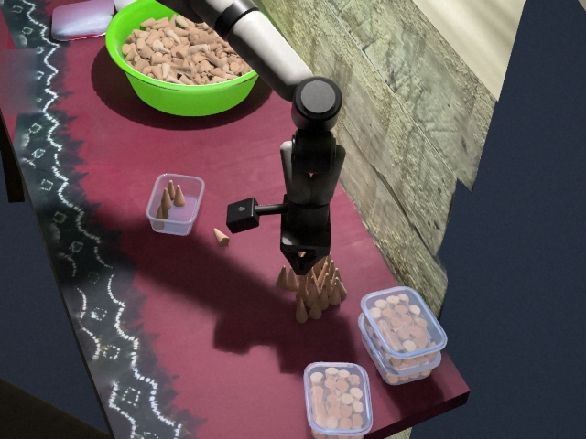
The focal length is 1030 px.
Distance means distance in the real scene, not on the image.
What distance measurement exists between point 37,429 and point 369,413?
81.9cm

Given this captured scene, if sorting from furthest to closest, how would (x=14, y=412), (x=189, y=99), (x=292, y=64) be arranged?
1. (x=14, y=412)
2. (x=189, y=99)
3. (x=292, y=64)

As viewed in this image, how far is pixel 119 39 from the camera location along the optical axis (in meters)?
1.825

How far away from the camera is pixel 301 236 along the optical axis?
4.544ft

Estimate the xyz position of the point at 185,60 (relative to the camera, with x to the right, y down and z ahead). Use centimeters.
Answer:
(-18.7, -27.7, 179.0)

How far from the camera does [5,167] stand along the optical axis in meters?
2.534

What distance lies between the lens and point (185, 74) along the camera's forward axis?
5.761 ft

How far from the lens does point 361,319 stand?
1440 mm

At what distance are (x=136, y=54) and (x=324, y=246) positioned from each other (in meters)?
0.632

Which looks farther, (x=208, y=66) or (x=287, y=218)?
(x=208, y=66)

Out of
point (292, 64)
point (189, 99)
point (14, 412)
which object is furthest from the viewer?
point (14, 412)

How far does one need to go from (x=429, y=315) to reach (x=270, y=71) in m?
0.394

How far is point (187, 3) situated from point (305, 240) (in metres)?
0.358

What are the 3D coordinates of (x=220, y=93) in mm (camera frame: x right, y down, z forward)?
(-124, -214, 1747)

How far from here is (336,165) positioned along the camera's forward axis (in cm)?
135.5

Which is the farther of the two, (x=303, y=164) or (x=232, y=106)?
(x=232, y=106)

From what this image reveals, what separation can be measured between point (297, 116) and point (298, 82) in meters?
0.044

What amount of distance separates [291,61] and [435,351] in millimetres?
427

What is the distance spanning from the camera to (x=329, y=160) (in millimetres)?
1339

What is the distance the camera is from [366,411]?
133.4 cm

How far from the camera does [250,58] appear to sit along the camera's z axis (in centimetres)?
135.5

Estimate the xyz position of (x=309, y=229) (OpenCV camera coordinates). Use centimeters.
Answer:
(2.3, 1.3, 138.3)

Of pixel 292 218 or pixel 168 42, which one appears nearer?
pixel 292 218
